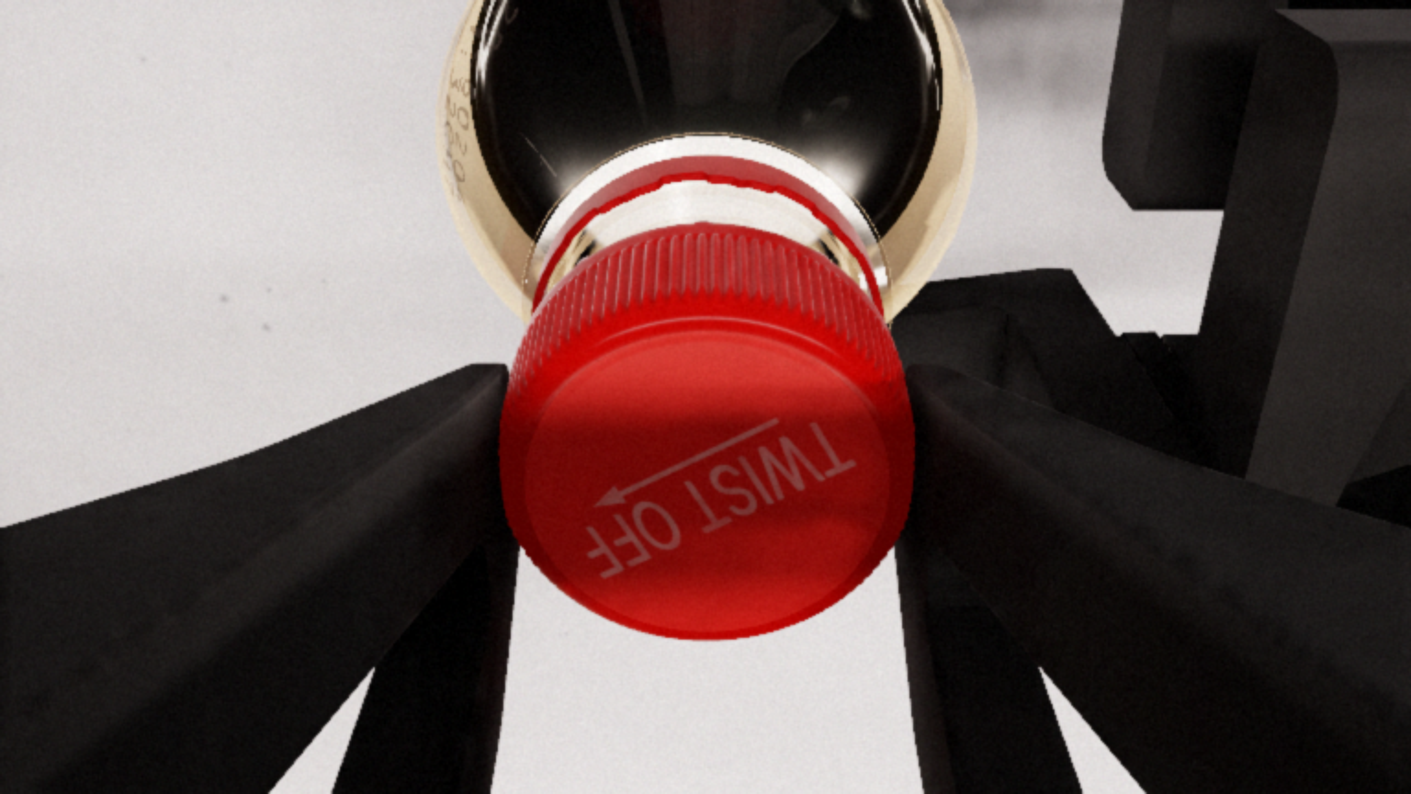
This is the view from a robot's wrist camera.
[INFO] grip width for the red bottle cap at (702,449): 2.8 cm
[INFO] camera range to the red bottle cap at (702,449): 8.6 cm
